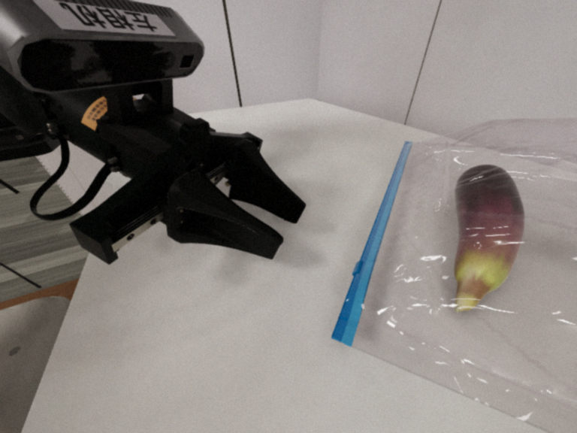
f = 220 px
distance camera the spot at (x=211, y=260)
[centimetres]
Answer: 19.4 cm
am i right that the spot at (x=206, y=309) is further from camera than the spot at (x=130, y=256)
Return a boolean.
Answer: false
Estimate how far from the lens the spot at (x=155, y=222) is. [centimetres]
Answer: 13.4 cm
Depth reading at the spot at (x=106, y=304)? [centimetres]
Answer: 16.4 cm
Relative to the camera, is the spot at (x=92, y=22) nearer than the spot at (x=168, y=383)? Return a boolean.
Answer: true
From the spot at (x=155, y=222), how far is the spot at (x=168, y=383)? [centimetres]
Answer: 9.2 cm
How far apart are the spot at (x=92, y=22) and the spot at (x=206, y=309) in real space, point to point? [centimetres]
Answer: 15.9 cm
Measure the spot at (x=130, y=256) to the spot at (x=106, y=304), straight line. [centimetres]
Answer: 4.8 cm
